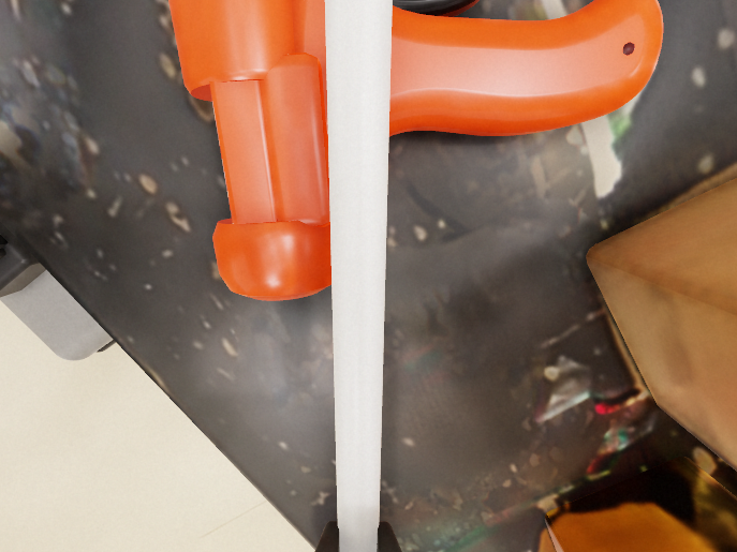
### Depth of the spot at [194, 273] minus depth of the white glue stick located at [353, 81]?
76 mm

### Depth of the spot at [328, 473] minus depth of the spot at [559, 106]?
54 mm

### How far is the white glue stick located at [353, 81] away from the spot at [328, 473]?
152 mm

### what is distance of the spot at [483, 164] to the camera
132 mm

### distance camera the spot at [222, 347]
145 mm

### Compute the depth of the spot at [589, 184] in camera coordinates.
134 mm

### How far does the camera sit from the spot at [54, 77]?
124 mm

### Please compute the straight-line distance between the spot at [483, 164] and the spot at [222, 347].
114 mm

